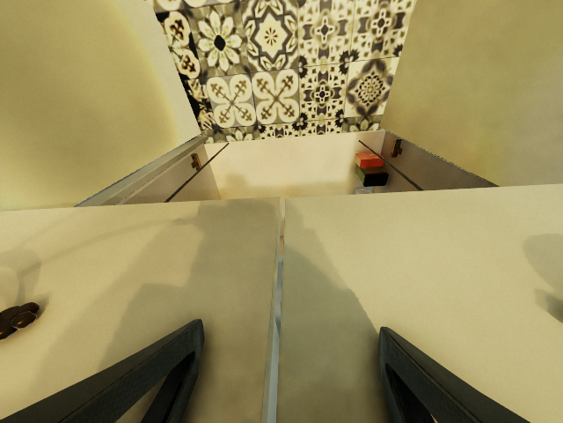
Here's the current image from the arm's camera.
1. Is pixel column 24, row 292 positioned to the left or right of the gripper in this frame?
left
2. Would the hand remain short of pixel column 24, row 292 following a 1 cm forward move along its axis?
yes
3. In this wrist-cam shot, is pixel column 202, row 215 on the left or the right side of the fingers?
left
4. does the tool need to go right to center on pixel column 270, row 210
no
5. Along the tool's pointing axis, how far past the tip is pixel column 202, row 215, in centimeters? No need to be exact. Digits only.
10
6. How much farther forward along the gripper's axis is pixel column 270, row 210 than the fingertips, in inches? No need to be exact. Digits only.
4
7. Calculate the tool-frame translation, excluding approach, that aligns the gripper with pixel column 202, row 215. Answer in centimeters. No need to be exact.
left 9; up 3
